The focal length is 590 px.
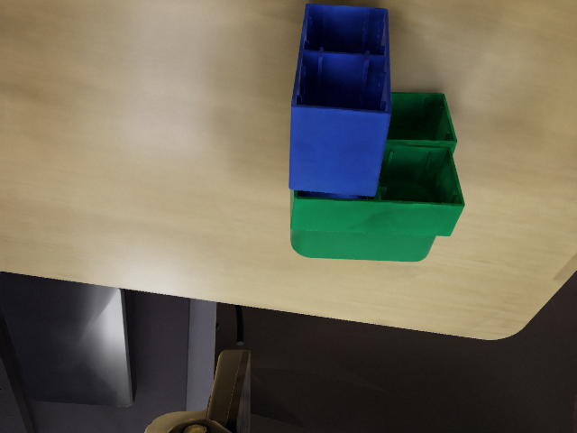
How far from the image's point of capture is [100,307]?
0.456 metres

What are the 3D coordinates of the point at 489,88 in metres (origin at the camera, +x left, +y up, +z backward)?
(-0.087, 0.055, -0.254)

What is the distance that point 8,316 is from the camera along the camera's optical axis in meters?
0.464

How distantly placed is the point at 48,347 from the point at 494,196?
0.385 metres

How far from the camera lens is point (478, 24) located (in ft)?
0.765

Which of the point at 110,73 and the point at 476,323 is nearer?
the point at 110,73

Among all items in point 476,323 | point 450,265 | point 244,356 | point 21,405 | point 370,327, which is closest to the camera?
point 244,356

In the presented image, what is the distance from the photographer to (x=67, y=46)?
0.784 feet

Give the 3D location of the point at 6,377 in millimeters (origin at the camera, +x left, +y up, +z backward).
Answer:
(258, -148, -538)

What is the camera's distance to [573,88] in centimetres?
25.4

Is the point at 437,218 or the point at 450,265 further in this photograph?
the point at 450,265

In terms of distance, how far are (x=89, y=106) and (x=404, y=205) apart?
145 mm

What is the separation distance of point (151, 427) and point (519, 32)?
20.4 cm

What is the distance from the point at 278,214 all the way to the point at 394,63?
0.333ft

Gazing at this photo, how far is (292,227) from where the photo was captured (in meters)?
0.224

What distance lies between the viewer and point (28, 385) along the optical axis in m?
0.542

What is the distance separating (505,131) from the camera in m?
0.270
